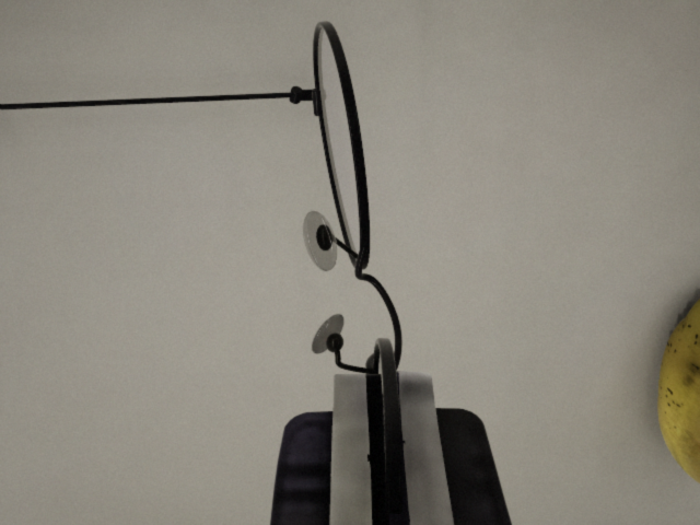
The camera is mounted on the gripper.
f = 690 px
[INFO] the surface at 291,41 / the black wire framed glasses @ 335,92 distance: 0.070 m.
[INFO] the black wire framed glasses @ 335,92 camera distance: 0.135 m.
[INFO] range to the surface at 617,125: 0.246 m.
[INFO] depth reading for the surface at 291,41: 0.196 m.
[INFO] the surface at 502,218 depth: 0.258 m.
